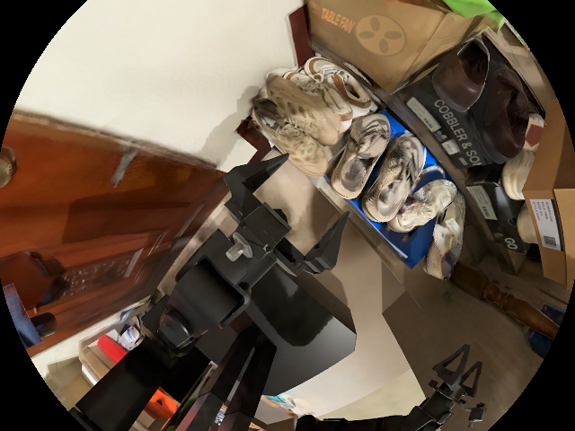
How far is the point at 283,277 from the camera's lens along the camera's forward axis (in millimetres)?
662

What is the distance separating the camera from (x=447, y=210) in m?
0.40

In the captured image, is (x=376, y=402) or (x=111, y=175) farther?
(x=376, y=402)

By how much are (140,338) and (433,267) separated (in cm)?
137.7

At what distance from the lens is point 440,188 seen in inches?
15.22

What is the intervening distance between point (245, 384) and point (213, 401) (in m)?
0.16

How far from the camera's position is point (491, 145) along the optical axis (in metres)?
0.20

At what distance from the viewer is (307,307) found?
65.6 centimetres

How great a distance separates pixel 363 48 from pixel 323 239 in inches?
14.46

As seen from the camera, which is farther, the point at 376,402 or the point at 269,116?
the point at 376,402

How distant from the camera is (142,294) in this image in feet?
2.97

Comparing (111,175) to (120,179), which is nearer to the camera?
(111,175)

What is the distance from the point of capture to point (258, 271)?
0.20 m

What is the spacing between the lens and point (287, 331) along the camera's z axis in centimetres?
67.3

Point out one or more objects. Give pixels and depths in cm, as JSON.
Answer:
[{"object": "tan sneakers", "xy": [314, 118], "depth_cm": 43.3}]

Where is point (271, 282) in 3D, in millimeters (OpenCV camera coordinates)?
(-54, 230, 669)

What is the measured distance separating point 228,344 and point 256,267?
2.474 ft

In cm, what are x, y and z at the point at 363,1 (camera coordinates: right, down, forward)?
(11.6, -32.8, 16.8)
